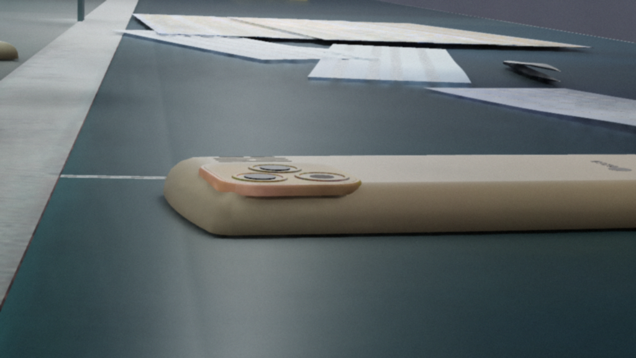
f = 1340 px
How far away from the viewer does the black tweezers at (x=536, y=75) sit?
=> Estimated at 70.9 centimeters.
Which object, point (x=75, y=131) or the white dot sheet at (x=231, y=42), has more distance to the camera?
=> The white dot sheet at (x=231, y=42) is farther.
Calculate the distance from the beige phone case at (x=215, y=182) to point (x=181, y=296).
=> I get 5.8 centimeters.
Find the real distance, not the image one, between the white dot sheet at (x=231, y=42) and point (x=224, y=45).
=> Around 3.4 centimeters.
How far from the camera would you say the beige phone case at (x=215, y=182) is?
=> Around 27.0 centimeters.
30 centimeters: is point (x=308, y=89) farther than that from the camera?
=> yes
